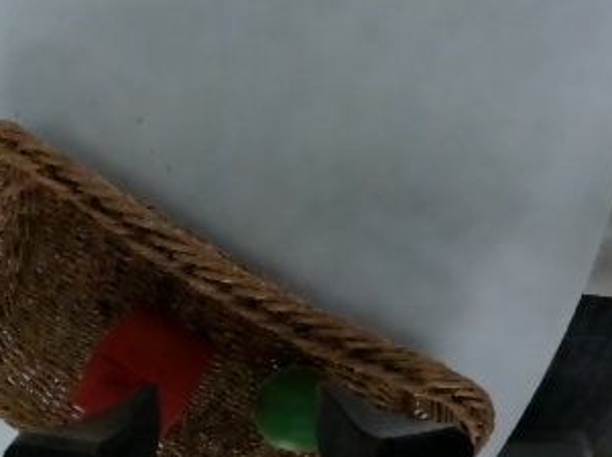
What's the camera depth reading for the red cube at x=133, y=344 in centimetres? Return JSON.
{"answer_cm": 20.8}
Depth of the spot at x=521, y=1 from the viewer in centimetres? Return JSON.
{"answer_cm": 18.5}
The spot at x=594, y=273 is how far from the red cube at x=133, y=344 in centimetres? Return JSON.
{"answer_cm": 54.3}
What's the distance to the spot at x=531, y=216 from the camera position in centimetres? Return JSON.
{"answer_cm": 22.2}
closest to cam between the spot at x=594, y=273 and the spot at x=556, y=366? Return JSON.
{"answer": "spot at x=594, y=273"}
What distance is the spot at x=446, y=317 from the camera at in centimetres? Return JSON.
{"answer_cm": 24.6}
